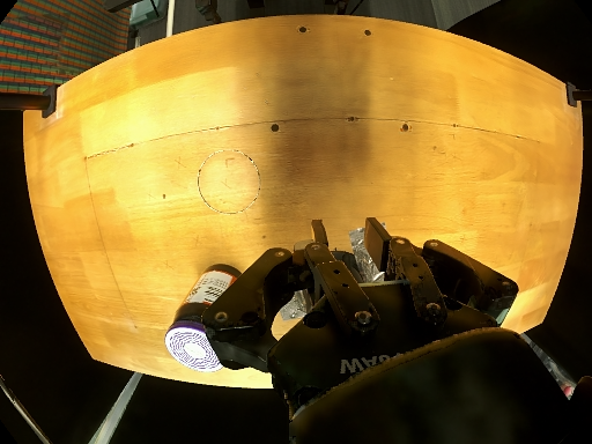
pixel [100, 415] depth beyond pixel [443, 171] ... 0.07 m
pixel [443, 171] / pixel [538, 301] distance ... 0.47 m
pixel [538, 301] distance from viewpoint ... 0.36 m
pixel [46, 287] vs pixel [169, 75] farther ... Pixel [46, 287]
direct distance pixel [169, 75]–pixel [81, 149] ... 0.19 m
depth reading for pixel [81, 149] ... 0.26 m
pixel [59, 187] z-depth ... 0.28 m
